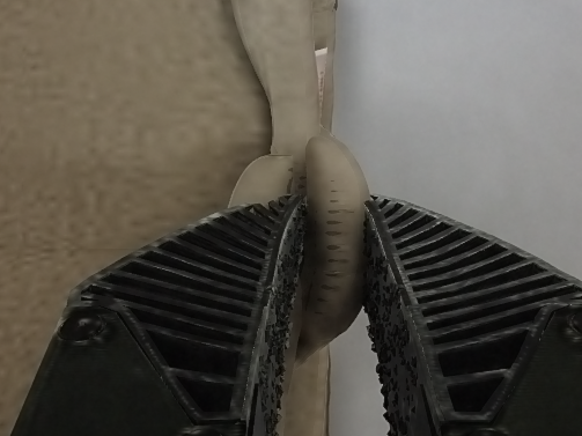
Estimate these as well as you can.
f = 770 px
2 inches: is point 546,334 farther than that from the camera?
yes
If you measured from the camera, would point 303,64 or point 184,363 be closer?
point 184,363
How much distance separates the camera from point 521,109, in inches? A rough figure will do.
9 inches
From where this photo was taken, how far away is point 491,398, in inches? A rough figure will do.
3 inches
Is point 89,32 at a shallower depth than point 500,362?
no
